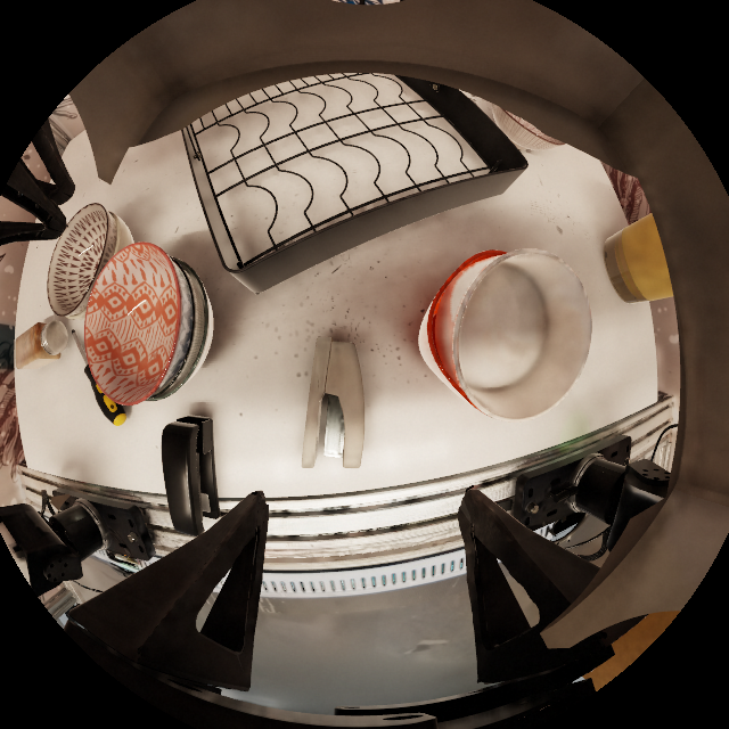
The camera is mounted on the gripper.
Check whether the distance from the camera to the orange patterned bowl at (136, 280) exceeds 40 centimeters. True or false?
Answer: False.
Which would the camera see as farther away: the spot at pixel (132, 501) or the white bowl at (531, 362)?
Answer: The spot at pixel (132, 501).
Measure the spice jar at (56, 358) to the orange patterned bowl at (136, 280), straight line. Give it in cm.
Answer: 22.7 centimeters.
